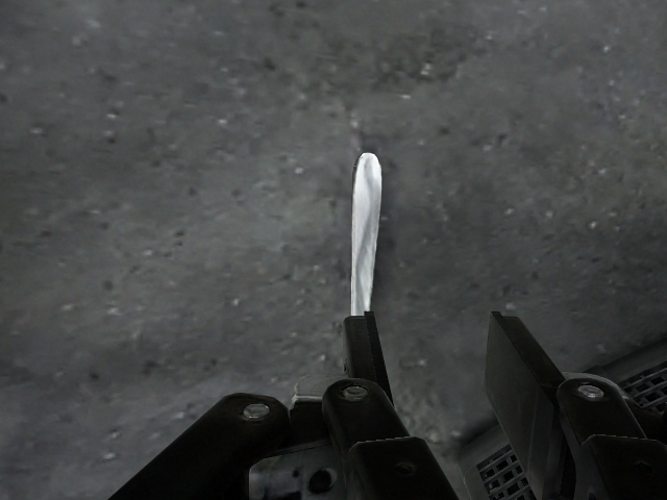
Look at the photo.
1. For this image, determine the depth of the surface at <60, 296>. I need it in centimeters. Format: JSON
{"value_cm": 28.5}
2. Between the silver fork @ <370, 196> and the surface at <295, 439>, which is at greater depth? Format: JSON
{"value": "silver fork @ <370, 196>"}
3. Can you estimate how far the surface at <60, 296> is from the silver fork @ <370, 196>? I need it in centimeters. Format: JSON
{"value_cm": 13.9}
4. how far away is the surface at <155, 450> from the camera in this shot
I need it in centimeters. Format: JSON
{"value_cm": 30.9}
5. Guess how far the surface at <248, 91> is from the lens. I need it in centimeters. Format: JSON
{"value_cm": 26.5}
